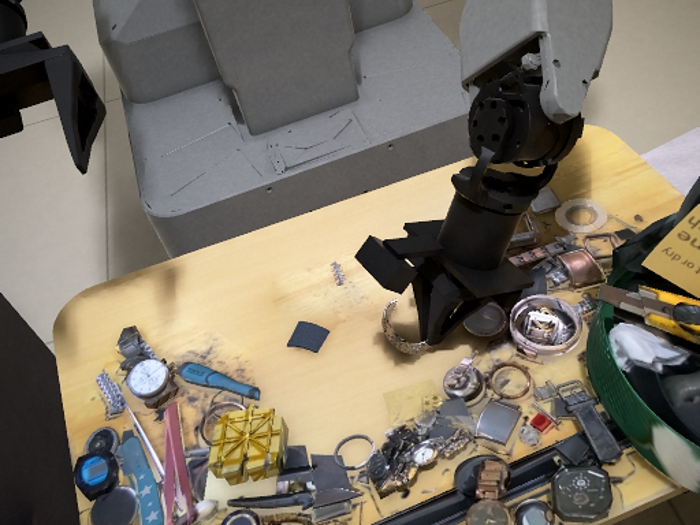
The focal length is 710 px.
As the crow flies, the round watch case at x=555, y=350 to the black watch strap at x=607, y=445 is 9.7 centimetres.
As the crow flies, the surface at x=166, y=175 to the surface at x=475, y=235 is 54.3 centimetres.
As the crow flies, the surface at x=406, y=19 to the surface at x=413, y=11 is 2.5 centimetres.
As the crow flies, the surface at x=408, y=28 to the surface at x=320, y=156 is 31.2 centimetres.
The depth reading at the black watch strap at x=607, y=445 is 56.9 centimetres.
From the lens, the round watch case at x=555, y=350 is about 63.5 centimetres away.
